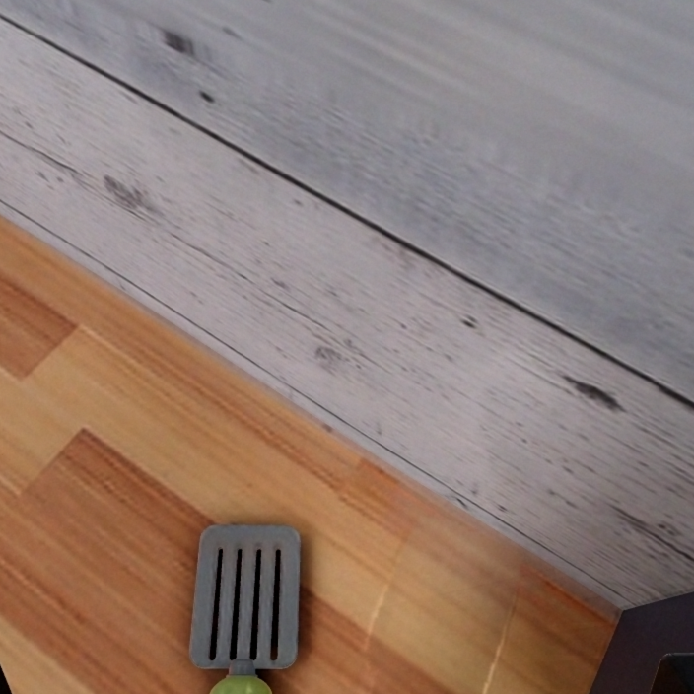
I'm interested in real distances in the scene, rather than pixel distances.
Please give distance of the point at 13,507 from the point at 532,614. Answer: around 17.6 cm
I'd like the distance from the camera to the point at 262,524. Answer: around 21.9 cm
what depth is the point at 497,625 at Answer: around 21.0 cm
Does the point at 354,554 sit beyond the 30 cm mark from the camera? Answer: nope
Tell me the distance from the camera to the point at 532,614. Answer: around 21.3 cm
